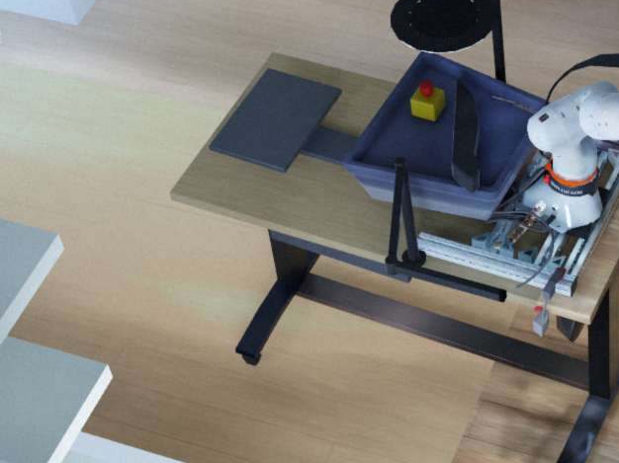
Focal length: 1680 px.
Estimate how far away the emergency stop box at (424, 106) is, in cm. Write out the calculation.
Physical span: about 9.1 cm
Endpoints: (418, 117), (436, 88)
Span in pixels = sqrt((436 - 418)^2 + (117 - 88)^2) = 34 px
Distance from the camera = focal length * physical span / span in pixels = 1680 * 9.1 / 34 = 449.6 cm
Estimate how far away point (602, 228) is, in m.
4.32
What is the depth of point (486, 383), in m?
4.98
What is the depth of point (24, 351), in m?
2.95
